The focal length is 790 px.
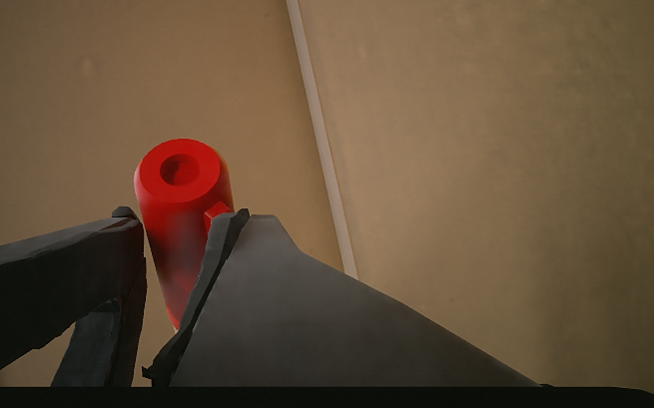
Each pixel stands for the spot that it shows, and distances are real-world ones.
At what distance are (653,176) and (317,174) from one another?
0.401ft

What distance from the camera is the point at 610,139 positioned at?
224 millimetres

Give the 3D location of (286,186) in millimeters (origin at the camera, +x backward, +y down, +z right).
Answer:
(-296, -7, -15)

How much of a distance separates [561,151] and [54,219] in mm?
179

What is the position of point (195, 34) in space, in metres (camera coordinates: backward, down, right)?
(-0.305, -0.065, -0.051)

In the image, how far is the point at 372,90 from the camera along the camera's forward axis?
0.248m

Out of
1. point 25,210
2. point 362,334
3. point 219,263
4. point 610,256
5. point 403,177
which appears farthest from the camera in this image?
point 25,210

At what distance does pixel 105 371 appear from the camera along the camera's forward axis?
0.101 metres

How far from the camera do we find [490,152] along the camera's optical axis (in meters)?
0.235

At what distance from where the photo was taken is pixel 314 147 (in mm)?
299

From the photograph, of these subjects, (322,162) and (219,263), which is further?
(322,162)

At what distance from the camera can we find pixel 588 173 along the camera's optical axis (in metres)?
0.225

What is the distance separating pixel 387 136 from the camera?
0.804 feet

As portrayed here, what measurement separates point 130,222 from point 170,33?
0.210 meters

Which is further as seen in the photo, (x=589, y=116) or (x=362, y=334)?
(x=589, y=116)

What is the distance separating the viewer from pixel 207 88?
0.301 meters

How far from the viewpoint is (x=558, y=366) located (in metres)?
0.223

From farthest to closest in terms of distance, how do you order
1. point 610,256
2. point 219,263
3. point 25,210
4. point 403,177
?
point 25,210
point 403,177
point 610,256
point 219,263

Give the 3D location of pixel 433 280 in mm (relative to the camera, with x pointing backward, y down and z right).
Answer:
(-237, 23, 32)

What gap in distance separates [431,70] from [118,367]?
164mm

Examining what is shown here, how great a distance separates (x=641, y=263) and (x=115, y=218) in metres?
0.160

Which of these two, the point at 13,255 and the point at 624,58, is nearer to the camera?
the point at 13,255

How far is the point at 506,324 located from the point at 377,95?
0.080 m
